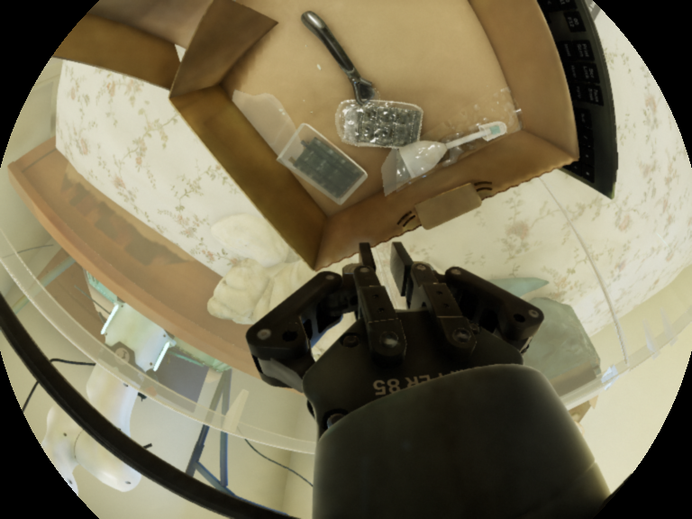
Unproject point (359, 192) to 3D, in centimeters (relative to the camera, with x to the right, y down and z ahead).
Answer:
(1.7, -7.9, 28.4)

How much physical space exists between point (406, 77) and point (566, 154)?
0.172m

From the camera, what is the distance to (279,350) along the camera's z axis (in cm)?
8.1

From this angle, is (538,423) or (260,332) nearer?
(538,423)

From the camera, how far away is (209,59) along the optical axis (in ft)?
0.467

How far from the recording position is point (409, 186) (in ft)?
0.825

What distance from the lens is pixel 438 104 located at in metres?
0.206

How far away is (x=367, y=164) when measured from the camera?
26.0 cm

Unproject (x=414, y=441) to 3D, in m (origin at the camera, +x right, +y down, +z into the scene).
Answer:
(0.012, 0.031, 0.033)

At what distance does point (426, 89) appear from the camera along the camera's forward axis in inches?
7.79

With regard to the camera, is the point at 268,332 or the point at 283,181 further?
the point at 283,181

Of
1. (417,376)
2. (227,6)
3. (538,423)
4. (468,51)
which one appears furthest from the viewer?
(468,51)

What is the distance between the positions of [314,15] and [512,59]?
0.189 meters

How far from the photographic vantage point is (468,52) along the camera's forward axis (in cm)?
16.3

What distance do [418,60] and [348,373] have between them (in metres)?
0.263

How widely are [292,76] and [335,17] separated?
0.077 metres

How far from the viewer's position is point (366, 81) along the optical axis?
0.633ft
